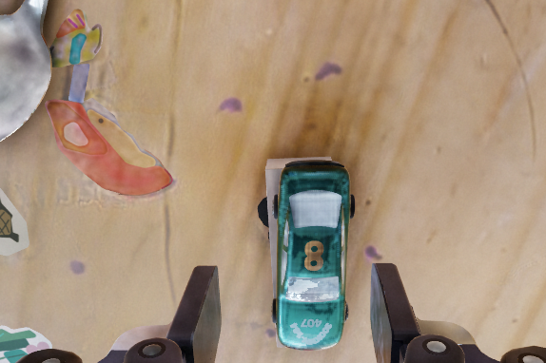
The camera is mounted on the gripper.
the green toy car near (305, 194) length estimate	72 millimetres
width across the green toy car near (305, 194)	25 millimetres
